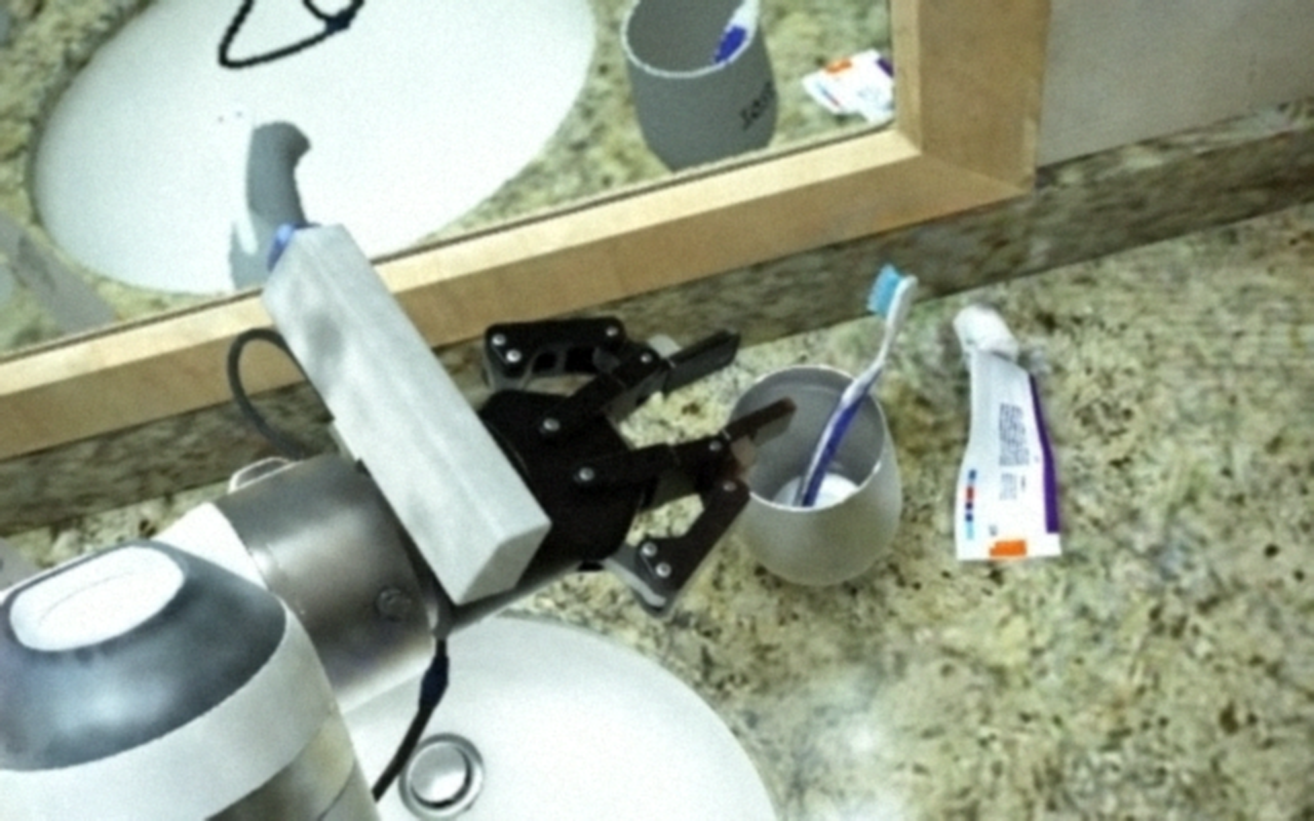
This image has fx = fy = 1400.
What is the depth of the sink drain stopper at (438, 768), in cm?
88.4
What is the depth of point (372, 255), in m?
0.704
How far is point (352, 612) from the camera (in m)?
0.464
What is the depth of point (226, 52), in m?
0.576
